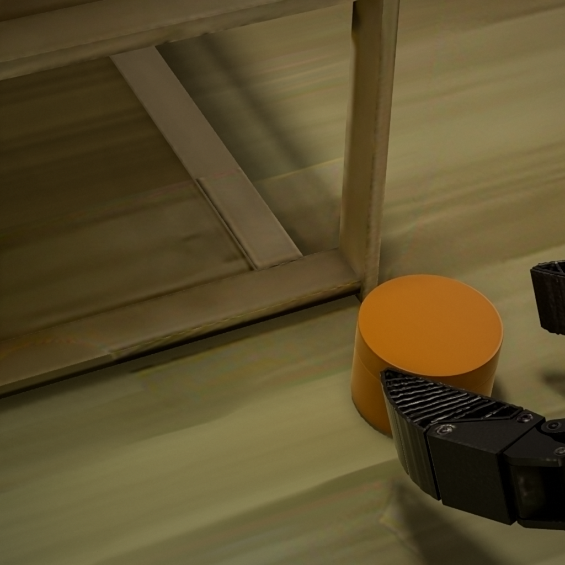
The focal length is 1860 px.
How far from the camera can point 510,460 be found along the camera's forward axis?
55.6 centimetres

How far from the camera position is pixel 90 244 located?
71.4 cm

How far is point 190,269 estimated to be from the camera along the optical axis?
70.7cm

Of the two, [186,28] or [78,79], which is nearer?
[186,28]

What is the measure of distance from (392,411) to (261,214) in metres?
0.153

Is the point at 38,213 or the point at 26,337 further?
the point at 38,213

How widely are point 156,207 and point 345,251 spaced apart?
0.078m

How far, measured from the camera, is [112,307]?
0.689 meters

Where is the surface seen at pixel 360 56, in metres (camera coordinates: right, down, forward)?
(0.027, -0.080, 0.657)

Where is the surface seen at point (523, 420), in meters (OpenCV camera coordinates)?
(0.074, 0.042, 0.571)

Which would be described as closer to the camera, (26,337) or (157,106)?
(26,337)

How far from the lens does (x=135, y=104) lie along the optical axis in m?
0.780

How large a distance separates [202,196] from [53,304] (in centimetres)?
8.5

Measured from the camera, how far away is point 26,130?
0.763 m

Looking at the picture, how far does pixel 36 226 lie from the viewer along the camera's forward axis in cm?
72.0

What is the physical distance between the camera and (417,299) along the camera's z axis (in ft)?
2.187

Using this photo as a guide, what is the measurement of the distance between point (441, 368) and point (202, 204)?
0.141 metres

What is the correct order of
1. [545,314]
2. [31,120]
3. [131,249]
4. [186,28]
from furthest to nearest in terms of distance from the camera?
[31,120]
[131,249]
[545,314]
[186,28]

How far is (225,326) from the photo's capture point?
689 millimetres

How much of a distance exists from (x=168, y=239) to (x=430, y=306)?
0.375ft

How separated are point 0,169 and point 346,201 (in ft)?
0.474

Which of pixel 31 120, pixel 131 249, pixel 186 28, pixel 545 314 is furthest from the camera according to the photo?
pixel 31 120

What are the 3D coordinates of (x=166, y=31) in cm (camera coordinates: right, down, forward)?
(-3.8, -8.1, 59.9)
